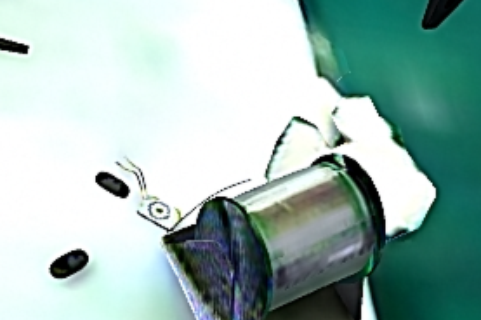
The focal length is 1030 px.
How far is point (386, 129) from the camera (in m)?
0.67
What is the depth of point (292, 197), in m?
0.51
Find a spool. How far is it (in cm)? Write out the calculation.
Pixel: (243, 286)
Edge pixels: (190, 304), (385, 218)
Size in the image = sqrt((385 - 190)**2 + (304 - 218)**2) = 213 px
True size ~ 11.3 cm
Depth = focal length * true size / size in the image = 1030 * 11.3 / 213 = 54.6 cm
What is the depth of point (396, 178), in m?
0.65
